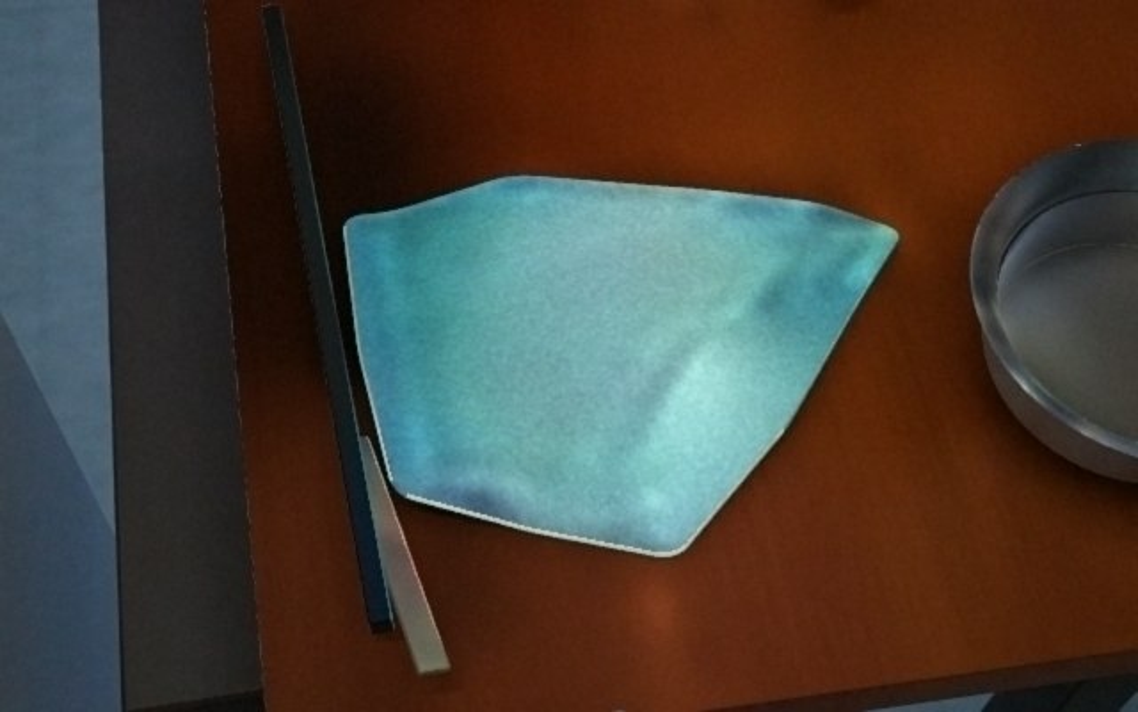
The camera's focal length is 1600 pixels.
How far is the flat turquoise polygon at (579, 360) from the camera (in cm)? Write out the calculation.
Physical size ≈ 12.3 cm
Edges: (355, 335), (810, 387)
Size in the image = sqrt((810 - 355)^2 + (387 - 335)^2) = 458 px
Depth = focal length * physical size / size in the image = 1600 * 12.3 / 458 = 43.0 cm
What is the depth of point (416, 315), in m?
0.44
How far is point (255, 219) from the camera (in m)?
0.46
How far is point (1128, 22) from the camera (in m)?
0.51
